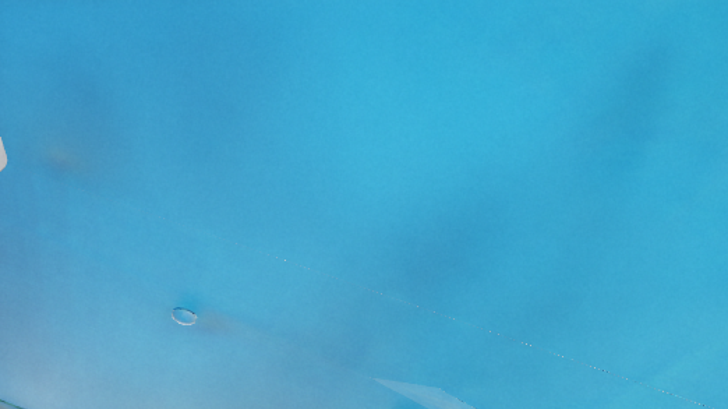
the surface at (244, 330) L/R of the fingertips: left
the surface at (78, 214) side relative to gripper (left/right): left
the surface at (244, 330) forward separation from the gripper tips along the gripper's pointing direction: 0.10 meters
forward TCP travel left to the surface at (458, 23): 0.05 meters
